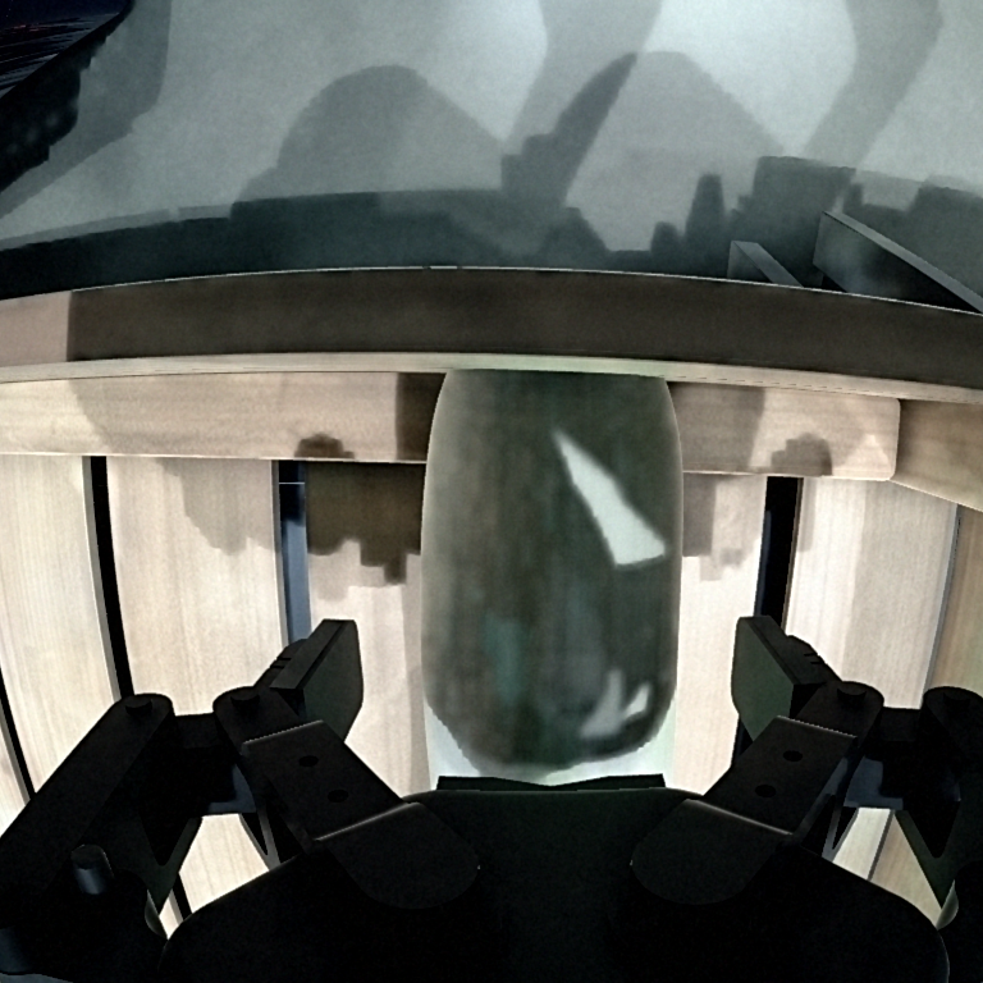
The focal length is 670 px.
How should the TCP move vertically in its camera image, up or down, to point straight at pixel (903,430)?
up
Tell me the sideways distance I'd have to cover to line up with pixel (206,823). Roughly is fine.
left by 13 centimetres
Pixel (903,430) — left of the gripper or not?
no
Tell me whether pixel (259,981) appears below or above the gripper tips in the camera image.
below
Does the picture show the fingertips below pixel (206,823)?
no
